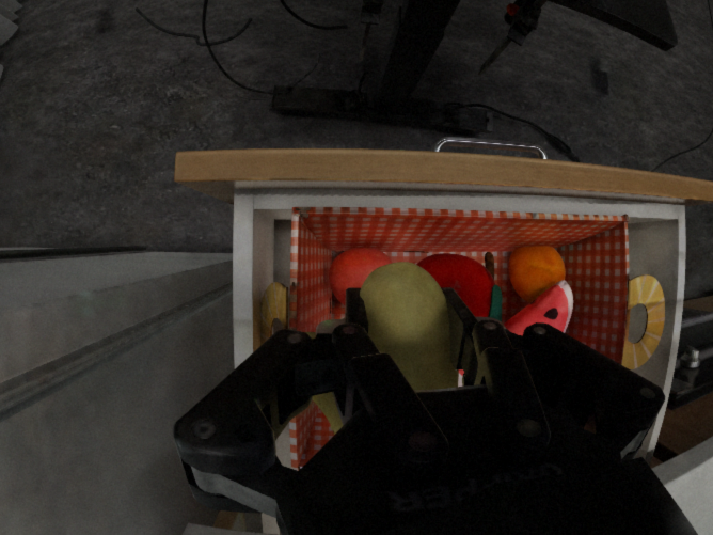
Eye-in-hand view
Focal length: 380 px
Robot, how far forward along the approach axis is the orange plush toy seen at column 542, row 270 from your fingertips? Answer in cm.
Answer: 10.6 centimeters
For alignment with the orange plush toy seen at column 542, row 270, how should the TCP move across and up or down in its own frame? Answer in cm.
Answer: right by 14.7 centimeters / down by 2.5 centimeters
